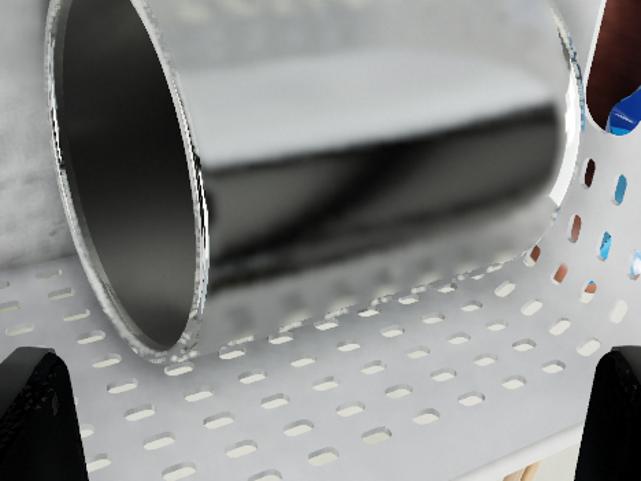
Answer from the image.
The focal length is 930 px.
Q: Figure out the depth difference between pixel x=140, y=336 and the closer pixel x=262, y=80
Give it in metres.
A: 0.034
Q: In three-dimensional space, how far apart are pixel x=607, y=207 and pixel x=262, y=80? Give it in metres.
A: 0.083
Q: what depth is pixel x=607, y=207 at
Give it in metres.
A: 0.179
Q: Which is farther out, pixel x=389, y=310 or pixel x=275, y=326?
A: pixel x=389, y=310
